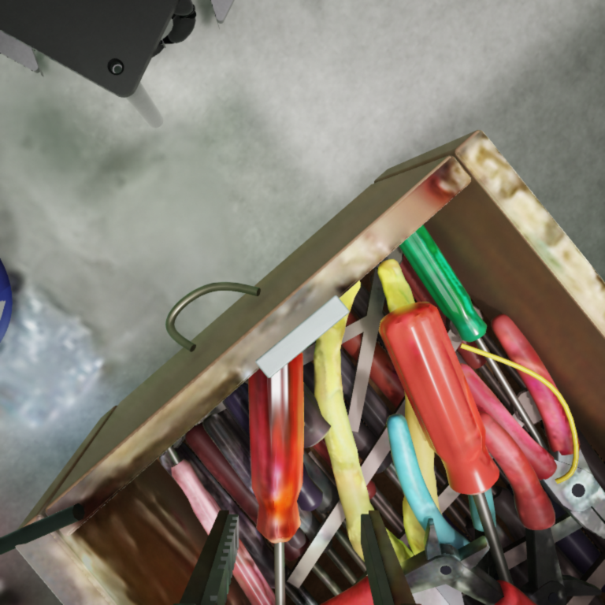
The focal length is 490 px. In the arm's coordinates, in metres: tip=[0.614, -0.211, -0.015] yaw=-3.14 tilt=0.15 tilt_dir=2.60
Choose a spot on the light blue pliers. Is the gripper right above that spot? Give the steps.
Light blue pliers: at (414, 494)
Where the gripper would land: (287, 471)
Error right in the image ≈ 0.057 m
Error up in the image ≈ -0.011 m
Image right, in the arm's axes = (cos(yaw), sin(yaw)) = (cos(-3.14), sin(-3.14)) = (-1.000, -0.002)
Image up, in the arm's axes = (-sin(yaw), cos(yaw)) = (0.002, -1.000)
Move = error right × image right + error up × image up = 0.057 × (-1.000, -0.002) + (-0.011) × (0.002, -1.000) = (-0.057, 0.011) m
Target = tip + move = (0.614, -0.211) + (-0.057, 0.011) = (0.557, -0.200) m
Distance to move = √((-0.057)² + 0.011²) = 0.058 m
Lined up (within 0.02 m)? 0.058 ≥ 0.02, so no
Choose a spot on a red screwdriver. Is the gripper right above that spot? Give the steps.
Red screwdriver: at (275, 430)
Where the gripper would land: (287, 471)
Error right in the image ≈ -0.006 m
Error up in the image ≈ 0.021 m
Image right, in the arm's axes = (cos(yaw), sin(yaw)) = (cos(-3.14), sin(-3.14)) = (-1.000, -0.002)
Image up, in the arm's axes = (-sin(yaw), cos(yaw)) = (0.002, -1.000)
Move = error right × image right + error up × image up = -0.006 × (-1.000, -0.002) + 0.021 × (0.002, -1.000) = (0.006, -0.021) m
Target = tip + move = (0.614, -0.211) + (0.006, -0.021) = (0.620, -0.232) m
Distance to move = √(0.006² + (-0.021)²) = 0.022 m
Lined up (within 0.02 m)? 0.022 ≥ 0.02, so no
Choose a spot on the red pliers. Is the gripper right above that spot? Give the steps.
Red pliers: at (573, 493)
Where the gripper would land: (287, 471)
Error right in the image ≈ 0.151 m
Error up in the image ≈ -0.028 m
Image right, in the arm's axes = (cos(yaw), sin(yaw)) = (cos(-3.14), sin(-3.14)) = (-1.000, -0.002)
Image up, in the arm's axes = (-sin(yaw), cos(yaw)) = (0.002, -1.000)
Move = error right × image right + error up × image up = 0.151 × (-1.000, -0.002) + (-0.028) × (0.002, -1.000) = (-0.151, 0.028) m
Target = tip + move = (0.614, -0.211) + (-0.151, 0.028) = (0.463, -0.183) m
Distance to move = √((-0.151)² + 0.028²) = 0.154 m
Lined up (within 0.02 m)? 0.154 ≥ 0.02, so no
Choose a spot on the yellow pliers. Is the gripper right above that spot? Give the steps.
Yellow pliers: at (353, 496)
Where the gripper would land: (287, 471)
Error right in the image ≈ 0.034 m
Error up in the image ≈ -0.024 m
Image right, in the arm's axes = (cos(yaw), sin(yaw)) = (cos(-3.14), sin(-3.14)) = (-1.000, -0.002)
Image up, in the arm's axes = (-sin(yaw), cos(yaw)) = (0.002, -1.000)
Move = error right × image right + error up × image up = 0.034 × (-1.000, -0.002) + (-0.024) × (0.002, -1.000) = (-0.034, 0.024) m
Target = tip + move = (0.614, -0.211) + (-0.034, 0.024) = (0.580, -0.187) m
Distance to move = √((-0.034)² + 0.024²) = 0.042 m
Lined up (within 0.02 m)? 0.042 ≥ 0.02, so no
